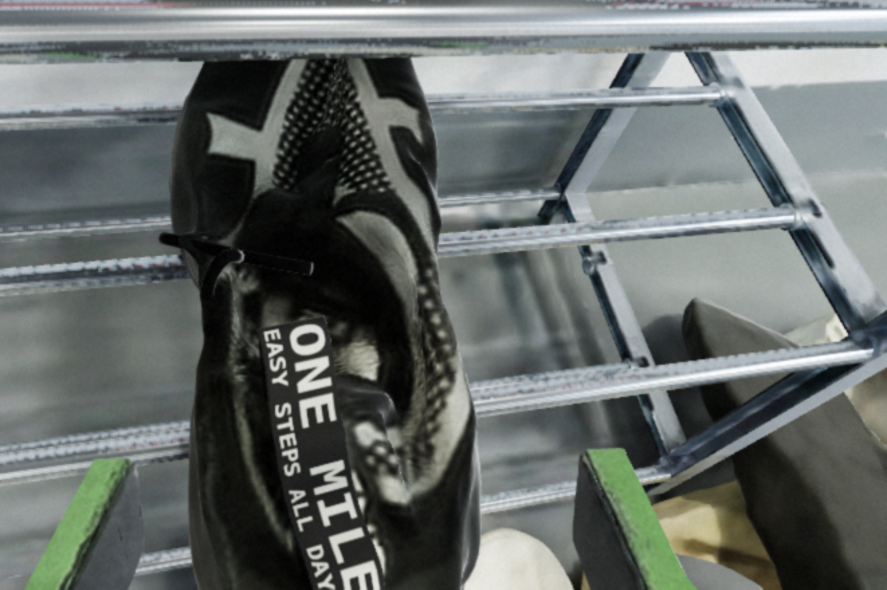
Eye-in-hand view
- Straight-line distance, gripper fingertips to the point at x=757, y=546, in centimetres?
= 33.9
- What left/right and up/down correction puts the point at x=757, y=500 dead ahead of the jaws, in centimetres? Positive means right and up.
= (20.2, -15.4)
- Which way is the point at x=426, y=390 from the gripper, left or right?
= right
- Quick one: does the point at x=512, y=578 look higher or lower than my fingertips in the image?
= lower
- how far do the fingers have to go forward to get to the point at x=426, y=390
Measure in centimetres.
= 4.1
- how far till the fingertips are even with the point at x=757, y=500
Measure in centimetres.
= 16.5
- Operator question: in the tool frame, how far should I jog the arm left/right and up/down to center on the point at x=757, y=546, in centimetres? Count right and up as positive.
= (21.5, -19.3)
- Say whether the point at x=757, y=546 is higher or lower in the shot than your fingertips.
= lower
